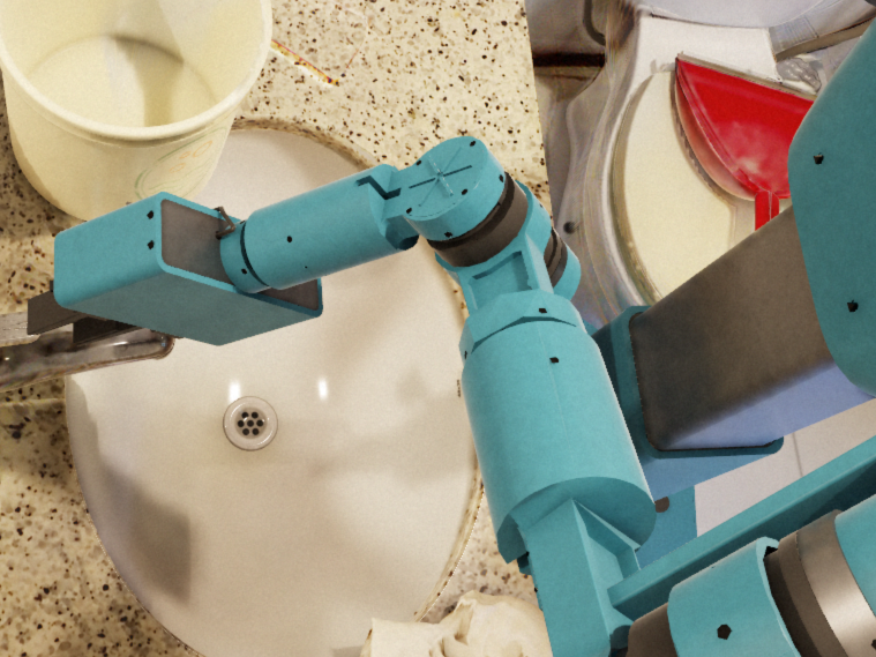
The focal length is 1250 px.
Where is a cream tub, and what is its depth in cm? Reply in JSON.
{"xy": [126, 15], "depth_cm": 102.5}
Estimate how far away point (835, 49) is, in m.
2.365
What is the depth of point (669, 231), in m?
1.662
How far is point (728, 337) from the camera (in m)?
0.974
